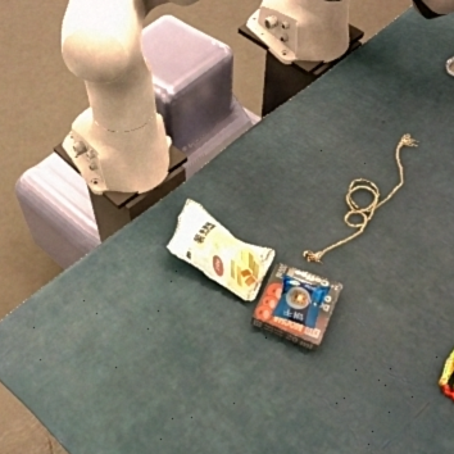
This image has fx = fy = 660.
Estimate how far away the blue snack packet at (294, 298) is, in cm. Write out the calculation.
Actual span ≈ 6.4 cm
Edges: (281, 294), (320, 307)
Span in pixels = √((320 - 281)² + (307 - 294)²) = 41 px
Distance from the camera = focal length × actual span / span in pixels = 660 × 6.4 / 41 = 103.0 cm
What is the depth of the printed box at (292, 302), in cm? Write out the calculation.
Actual span ≈ 11.0 cm
Edges: (264, 290), (329, 318)
Span in pixels = √((329 - 264)² + (318 - 290)²) = 71 px
Distance from the camera = focal length × actual span / span in pixels = 660 × 11.0 / 71 = 102.3 cm
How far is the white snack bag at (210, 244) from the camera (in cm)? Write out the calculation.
Actual span ≈ 17.1 cm
Edges: (177, 224), (264, 277)
Span in pixels = √((264 - 177)² + (277 - 224)²) = 102 px
Distance from the camera = focal length × actual span / span in pixels = 660 × 17.1 / 102 = 110.6 cm
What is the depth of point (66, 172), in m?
1.755
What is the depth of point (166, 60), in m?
1.371
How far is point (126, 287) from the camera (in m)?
1.125
